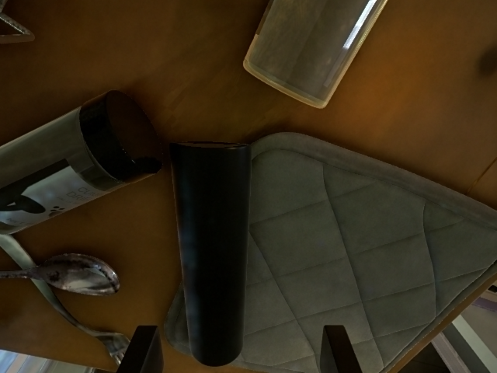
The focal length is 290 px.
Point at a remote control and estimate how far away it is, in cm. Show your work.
Pixel: (223, 264)
Edges: (180, 254), (247, 254)
Size in the image = 247 - 180 = 67 px
Actual size: about 4.2 cm
Distance = focal length * actual size / size in the image = 290 * 4.2 / 67 = 18.2 cm
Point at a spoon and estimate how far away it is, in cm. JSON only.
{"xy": [82, 266], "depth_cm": 20.4}
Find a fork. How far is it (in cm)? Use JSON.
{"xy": [122, 343], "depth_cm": 24.3}
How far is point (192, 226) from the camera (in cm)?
16.0
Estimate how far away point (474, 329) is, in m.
1.27
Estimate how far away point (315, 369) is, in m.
0.26
